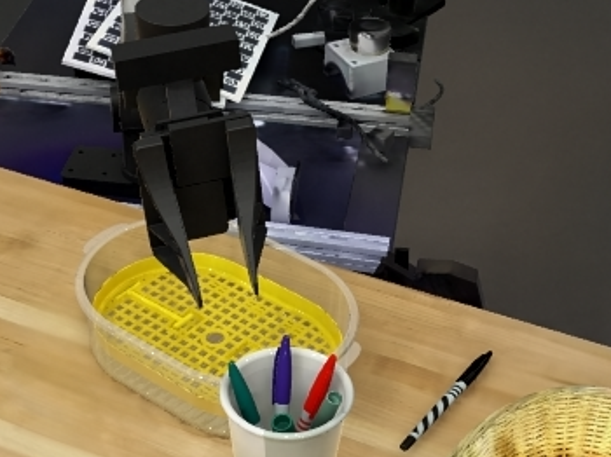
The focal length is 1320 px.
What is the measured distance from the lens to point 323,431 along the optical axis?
878 mm

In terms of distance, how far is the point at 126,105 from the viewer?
108.1 centimetres

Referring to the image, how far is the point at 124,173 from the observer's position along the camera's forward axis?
1.506 m

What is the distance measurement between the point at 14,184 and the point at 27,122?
30.9 centimetres

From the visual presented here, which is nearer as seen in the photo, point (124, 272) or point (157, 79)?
point (157, 79)

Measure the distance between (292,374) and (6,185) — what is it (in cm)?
51.2

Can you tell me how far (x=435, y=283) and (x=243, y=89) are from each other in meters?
0.399

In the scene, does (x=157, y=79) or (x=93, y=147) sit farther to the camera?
(x=93, y=147)

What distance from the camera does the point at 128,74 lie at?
93.5 cm

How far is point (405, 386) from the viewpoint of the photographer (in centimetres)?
111.0

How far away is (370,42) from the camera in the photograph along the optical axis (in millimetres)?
1705

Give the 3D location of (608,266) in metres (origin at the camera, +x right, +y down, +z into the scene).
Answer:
(0.643, 0.080, 2.801)

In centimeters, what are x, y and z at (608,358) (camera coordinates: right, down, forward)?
(26.2, 11.3, 114.4)

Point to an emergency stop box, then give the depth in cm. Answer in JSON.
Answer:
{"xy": [369, 53], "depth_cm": 171.6}

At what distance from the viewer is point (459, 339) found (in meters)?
1.161

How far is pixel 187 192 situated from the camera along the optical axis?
0.974 metres

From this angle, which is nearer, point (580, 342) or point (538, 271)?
point (580, 342)

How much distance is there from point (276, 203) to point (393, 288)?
0.935ft
